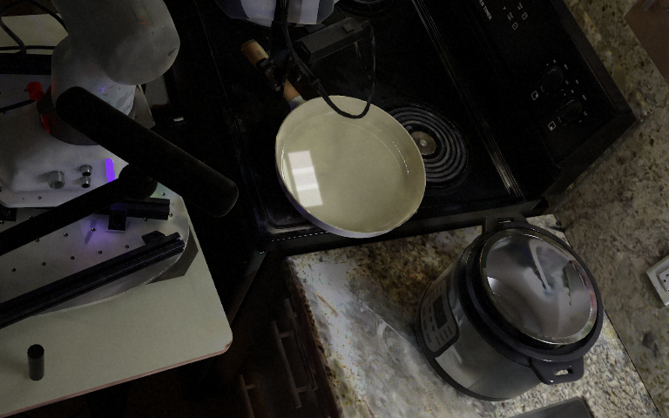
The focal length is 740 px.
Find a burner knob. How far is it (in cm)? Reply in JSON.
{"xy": [565, 111], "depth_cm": 133.8}
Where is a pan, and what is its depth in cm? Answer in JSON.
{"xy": [355, 173], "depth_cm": 135.7}
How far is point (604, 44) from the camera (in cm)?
139.7
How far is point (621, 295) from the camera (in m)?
1.433
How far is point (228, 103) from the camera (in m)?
1.382
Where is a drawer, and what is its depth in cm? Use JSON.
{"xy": [246, 390], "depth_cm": 166.6}
